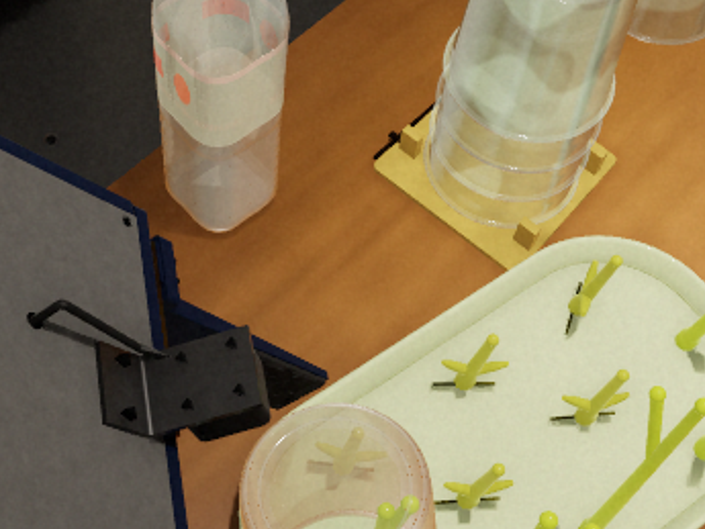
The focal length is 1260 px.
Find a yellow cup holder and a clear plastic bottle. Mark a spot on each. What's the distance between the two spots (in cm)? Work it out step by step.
Yellow cup holder: at (530, 235), depth ≈ 72.2 cm
Clear plastic bottle: at (221, 143), depth ≈ 64.3 cm
Difference in the image plane ≈ 17.4 cm
Depth difference = 72.2 - 64.3 = 7.9 cm
Straight-line distance = √(difference in the image plane² + depth difference²) = √(17.4² + 7.9²) = 19.1 cm
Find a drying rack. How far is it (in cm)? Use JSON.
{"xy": [661, 378], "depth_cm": 67.8}
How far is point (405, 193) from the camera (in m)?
0.748
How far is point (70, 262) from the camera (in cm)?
37.9
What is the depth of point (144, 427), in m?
0.368
